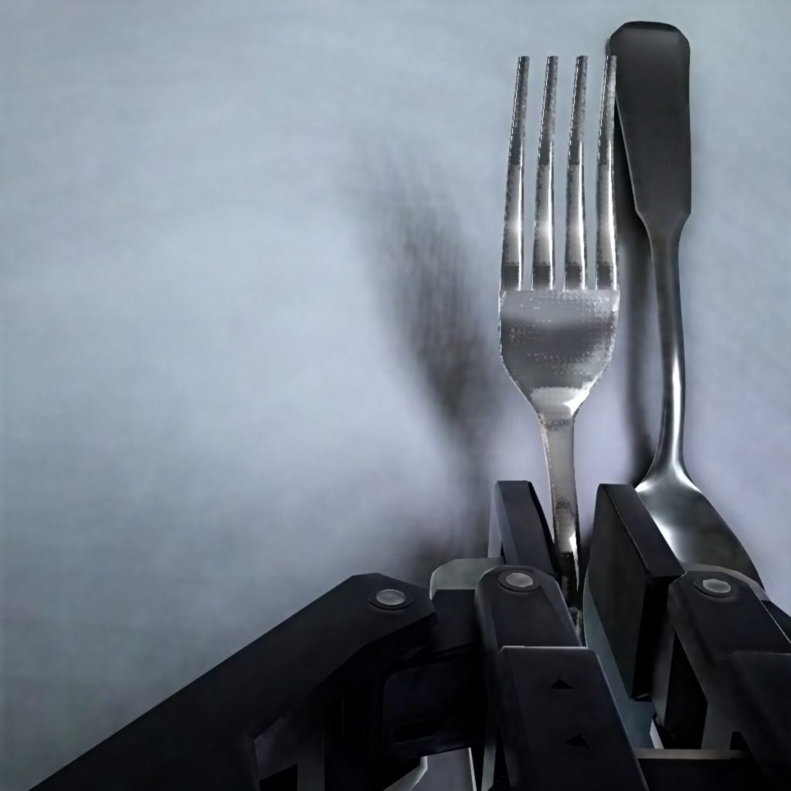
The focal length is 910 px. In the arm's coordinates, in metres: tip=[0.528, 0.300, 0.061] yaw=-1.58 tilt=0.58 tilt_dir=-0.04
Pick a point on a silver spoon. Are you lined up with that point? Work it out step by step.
Silver spoon: at (667, 201)
Spot straight below the gripper: (531, 546)
Offset right in the image ≈ 0.030 m
Offset up in the image ≈ 0.080 m
Image right, in the arm's axes = (cos(yaw), sin(yaw)) = (cos(-1.58), sin(-1.58)) = (-0.009, -1.000)
Image up, in the arm's axes = (-sin(yaw), cos(yaw)) = (1.000, -0.009)
Move = offset right · image right + offset up · image up = 0.030 · (-0.009, -1.000) + 0.080 · (1.000, -0.009) = (0.080, -0.031) m
Target = tip + move = (0.528, 0.300) + (0.080, -0.031) = (0.608, 0.269) m
Length of the move = √(0.080² + (-0.031)²) = 0.086 m
Lined up (within 0.02 m)? 0.086 ≥ 0.02, so no
